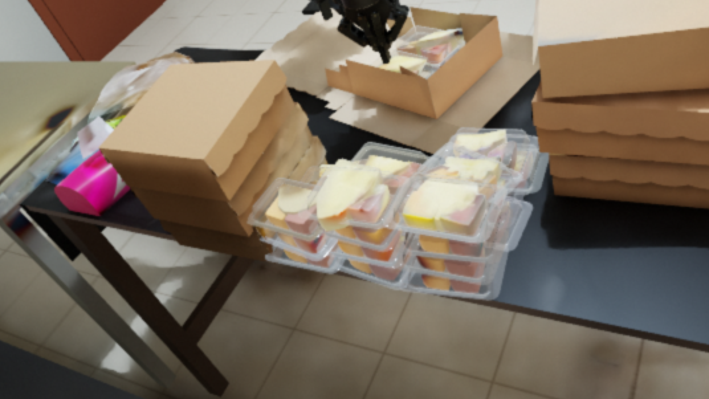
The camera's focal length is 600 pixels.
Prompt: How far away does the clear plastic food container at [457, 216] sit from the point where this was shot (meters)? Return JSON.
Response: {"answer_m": 0.688}

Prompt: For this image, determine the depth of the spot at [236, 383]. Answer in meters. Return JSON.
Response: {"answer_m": 1.870}

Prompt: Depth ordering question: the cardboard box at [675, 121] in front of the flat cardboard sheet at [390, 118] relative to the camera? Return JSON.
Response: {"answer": true}

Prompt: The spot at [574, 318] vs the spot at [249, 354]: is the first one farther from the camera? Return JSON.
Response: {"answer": false}

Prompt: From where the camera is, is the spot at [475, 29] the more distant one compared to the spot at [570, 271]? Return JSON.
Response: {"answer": true}

